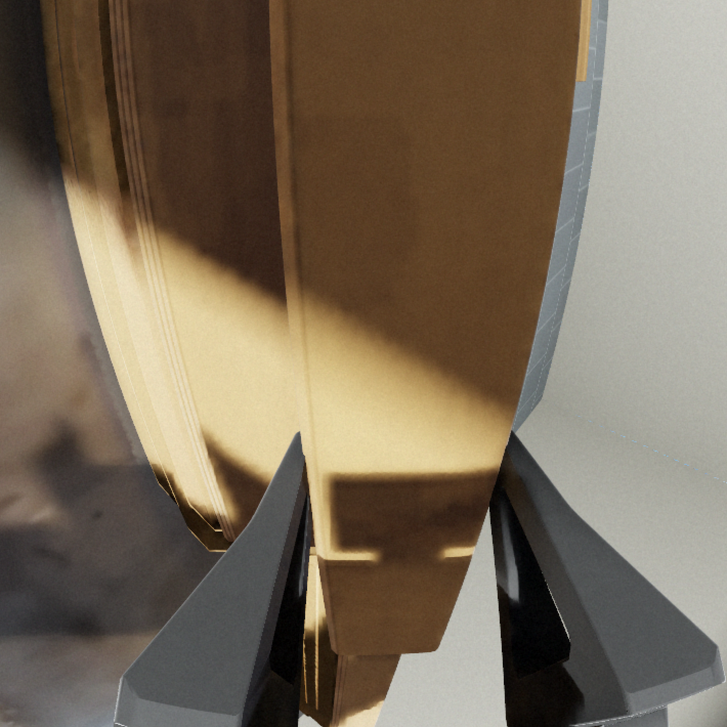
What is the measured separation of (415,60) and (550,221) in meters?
0.034

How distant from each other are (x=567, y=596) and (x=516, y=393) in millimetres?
42

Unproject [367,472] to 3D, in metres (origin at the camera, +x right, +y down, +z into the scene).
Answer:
(0.001, 0.025, 0.112)

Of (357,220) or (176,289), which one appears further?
(176,289)

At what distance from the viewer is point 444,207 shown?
0.241 feet

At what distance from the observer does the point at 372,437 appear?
104 mm

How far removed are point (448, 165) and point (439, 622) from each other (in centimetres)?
16.4

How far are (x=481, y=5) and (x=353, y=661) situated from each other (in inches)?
16.93

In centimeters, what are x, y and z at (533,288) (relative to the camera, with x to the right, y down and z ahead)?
(3.0, -1.3, 8.3)

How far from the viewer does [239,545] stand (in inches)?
3.37

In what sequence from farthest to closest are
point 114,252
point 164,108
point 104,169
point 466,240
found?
1. point 114,252
2. point 104,169
3. point 164,108
4. point 466,240

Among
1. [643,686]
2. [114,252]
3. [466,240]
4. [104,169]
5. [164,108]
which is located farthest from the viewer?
[114,252]

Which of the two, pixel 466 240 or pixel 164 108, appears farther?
pixel 164 108

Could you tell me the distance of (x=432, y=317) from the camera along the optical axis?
86 millimetres

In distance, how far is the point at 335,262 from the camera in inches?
3.11

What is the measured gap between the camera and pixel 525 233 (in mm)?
76

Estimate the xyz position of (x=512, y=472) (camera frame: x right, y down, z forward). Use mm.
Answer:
(33, 25, 105)

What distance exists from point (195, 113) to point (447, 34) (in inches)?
3.37

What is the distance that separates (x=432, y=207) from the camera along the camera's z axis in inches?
2.89

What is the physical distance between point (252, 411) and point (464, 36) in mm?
151

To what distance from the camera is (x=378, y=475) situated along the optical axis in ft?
0.369

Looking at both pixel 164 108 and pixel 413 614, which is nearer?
pixel 164 108

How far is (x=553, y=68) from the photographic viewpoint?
0.195ft
